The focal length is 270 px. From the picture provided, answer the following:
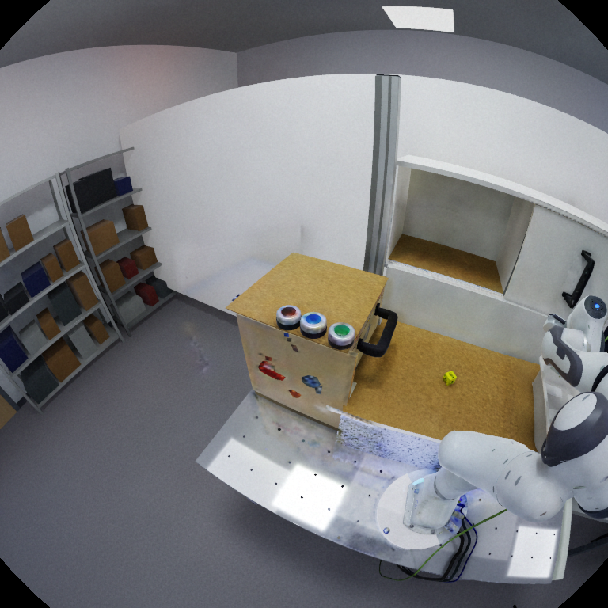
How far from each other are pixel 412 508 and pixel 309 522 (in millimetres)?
321

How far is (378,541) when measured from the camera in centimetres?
58.2

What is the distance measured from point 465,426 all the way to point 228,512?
55.19 inches

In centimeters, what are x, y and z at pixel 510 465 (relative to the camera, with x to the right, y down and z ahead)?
(33.1, 25.9, 29.5)

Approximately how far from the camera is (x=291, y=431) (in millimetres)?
925

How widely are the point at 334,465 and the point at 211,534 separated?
107.0cm

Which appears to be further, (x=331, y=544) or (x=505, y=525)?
(x=331, y=544)

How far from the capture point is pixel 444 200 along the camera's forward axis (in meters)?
1.049

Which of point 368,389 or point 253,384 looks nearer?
point 368,389

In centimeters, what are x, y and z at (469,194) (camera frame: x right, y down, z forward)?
(72.0, -47.8, 97.4)

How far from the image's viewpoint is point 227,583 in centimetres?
88.5

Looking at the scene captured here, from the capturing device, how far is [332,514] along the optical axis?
66.9 centimetres

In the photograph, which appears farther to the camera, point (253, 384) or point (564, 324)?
point (253, 384)

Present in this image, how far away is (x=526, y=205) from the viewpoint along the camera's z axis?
2.318 ft

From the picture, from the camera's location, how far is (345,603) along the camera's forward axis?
31.23 inches

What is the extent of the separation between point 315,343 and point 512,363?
847 millimetres

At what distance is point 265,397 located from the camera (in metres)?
1.025
